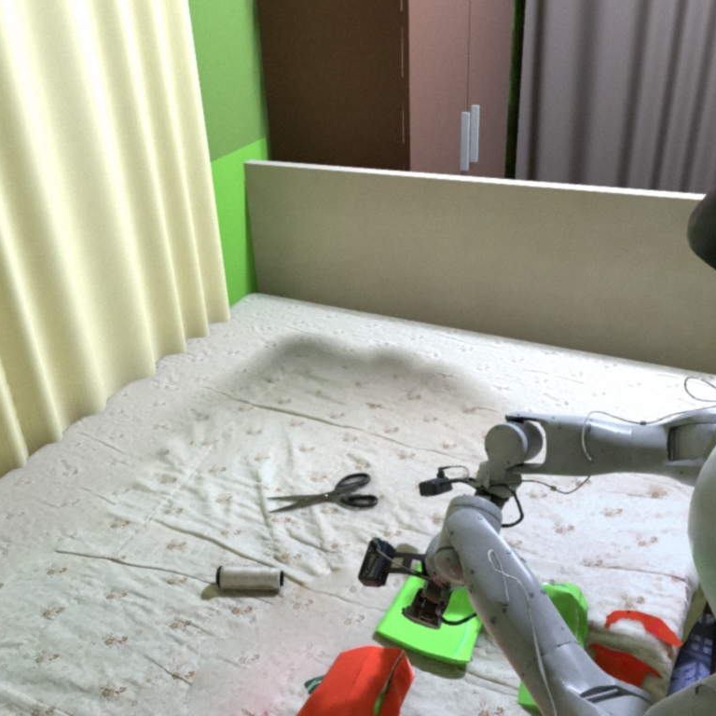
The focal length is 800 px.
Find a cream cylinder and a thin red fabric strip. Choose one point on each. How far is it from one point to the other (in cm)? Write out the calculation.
Cream cylinder: pixel (230, 573), depth ≈ 146.6 cm
Thin red fabric strip: pixel (660, 629), depth ≈ 135.5 cm
Gap across the image ≈ 74.6 cm
Depth gap = 146.6 - 135.5 = 11.1 cm
Straight-line distance = √(gap across the image² + depth gap²) = √(74.6² + 11.1²) = 75.4 cm
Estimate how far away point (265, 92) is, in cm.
251.4
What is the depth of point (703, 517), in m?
0.830
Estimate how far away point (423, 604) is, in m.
1.193
